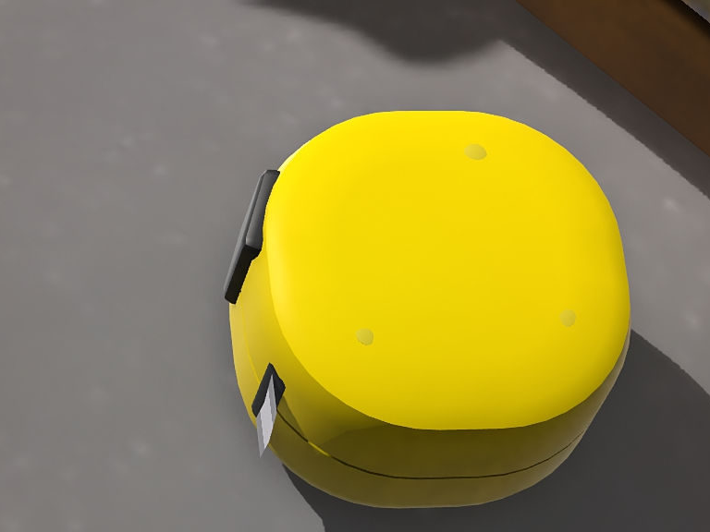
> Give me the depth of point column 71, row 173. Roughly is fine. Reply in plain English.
Point column 71, row 173 sits 0.65 metres from the camera.
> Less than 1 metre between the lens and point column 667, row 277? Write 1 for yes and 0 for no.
1
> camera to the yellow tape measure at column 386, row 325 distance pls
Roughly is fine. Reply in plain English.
In camera coordinates, the yellow tape measure at column 386, row 325 has a depth of 0.59 metres.
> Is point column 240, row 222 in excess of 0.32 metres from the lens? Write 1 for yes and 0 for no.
1
